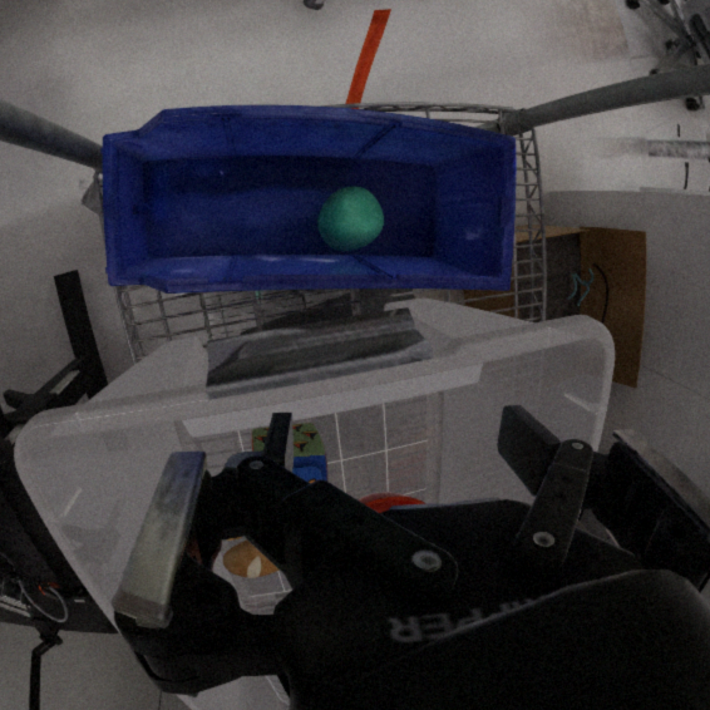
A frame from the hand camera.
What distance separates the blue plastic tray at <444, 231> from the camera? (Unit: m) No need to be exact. I'd say 0.42 metres.
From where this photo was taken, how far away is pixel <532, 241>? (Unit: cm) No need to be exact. Somewhere near 50 centimetres.
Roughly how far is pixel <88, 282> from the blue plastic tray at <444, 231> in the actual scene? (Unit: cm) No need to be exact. Around 104 centimetres.
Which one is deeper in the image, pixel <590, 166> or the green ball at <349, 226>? Pixel <590, 166>, it's more distant.
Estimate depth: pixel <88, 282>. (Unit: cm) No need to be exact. Looks like 97 centimetres.
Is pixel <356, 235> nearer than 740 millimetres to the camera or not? Yes.
